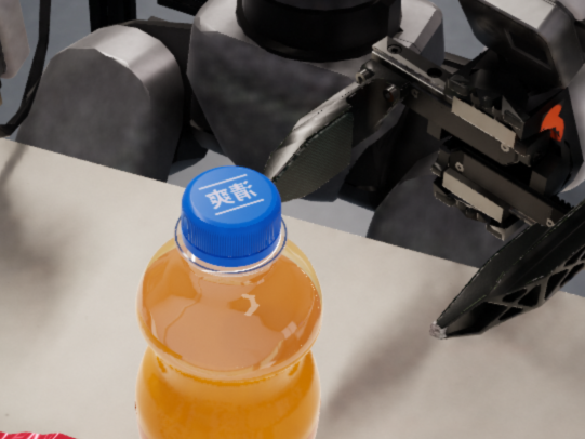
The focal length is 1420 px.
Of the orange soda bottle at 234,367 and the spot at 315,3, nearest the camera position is the orange soda bottle at 234,367.
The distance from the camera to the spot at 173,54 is thirty-four inches.
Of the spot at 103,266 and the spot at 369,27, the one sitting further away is the spot at 369,27.
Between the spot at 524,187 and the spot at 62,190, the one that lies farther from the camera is the spot at 62,190.
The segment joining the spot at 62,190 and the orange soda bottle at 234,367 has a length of nine inches.
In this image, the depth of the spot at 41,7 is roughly twenty-six inches.
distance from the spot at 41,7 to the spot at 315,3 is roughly seven inches
